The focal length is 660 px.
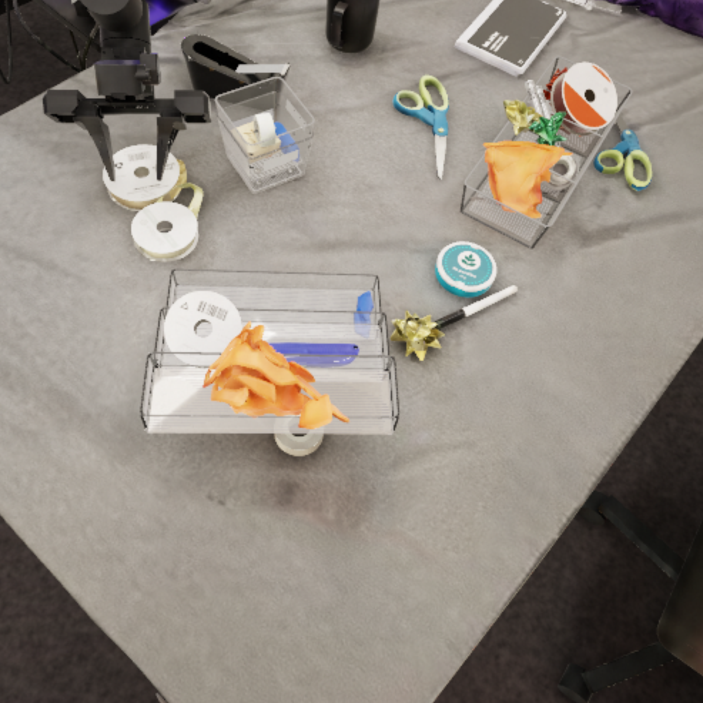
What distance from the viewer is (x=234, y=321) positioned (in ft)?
2.349

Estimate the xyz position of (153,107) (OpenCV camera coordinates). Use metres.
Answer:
(-0.237, -0.292, 0.794)

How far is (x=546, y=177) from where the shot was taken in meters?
0.912

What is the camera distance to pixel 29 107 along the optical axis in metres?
0.949

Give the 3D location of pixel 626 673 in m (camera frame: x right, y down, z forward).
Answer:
(0.513, 0.600, 1.240)

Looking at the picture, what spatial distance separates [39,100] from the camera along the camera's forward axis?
95.8cm

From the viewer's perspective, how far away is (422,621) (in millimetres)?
661

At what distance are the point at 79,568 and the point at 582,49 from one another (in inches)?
43.38

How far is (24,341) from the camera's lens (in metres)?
0.767

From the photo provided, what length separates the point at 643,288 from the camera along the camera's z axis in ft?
2.946

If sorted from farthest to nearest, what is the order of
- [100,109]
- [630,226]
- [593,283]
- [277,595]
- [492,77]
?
[492,77] > [630,226] > [593,283] > [100,109] > [277,595]

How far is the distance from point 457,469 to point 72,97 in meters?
0.608

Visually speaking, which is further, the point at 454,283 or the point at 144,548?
the point at 454,283

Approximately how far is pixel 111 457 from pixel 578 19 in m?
1.071

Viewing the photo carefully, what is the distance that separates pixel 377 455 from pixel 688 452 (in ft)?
3.794

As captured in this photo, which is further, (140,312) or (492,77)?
(492,77)

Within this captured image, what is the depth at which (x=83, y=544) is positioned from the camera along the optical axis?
26.15 inches
